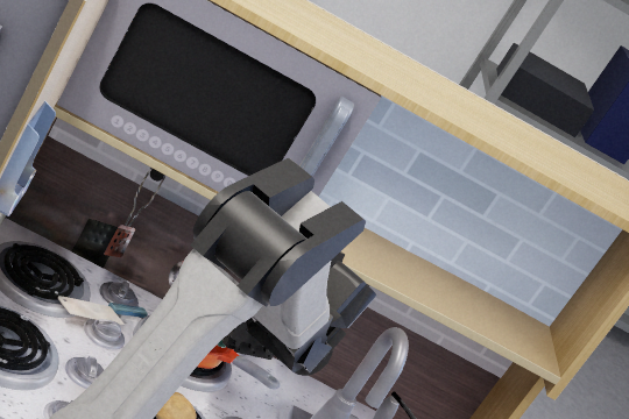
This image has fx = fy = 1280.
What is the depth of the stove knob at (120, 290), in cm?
164.6
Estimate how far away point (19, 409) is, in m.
1.372
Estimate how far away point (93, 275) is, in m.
1.673
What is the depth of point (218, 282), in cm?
104.5
